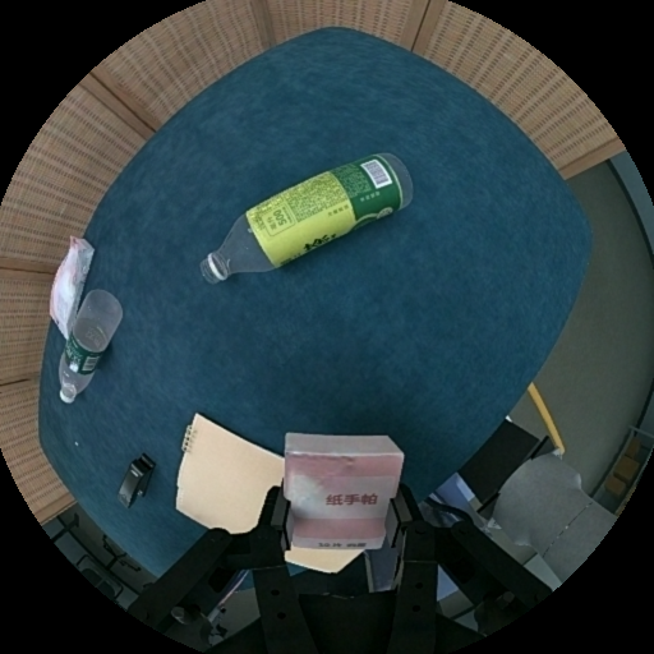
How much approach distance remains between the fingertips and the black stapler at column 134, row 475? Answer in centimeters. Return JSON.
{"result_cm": 10.1}

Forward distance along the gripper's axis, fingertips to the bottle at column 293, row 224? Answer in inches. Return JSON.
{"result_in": 3.4}

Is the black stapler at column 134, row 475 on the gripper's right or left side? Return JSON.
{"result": "left"}

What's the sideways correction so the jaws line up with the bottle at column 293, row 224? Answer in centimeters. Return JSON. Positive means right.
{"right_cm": -3.4}

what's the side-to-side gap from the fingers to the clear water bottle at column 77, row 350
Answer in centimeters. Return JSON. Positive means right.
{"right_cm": -33.4}

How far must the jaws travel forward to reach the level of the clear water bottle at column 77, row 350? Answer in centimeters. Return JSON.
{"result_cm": 8.8}

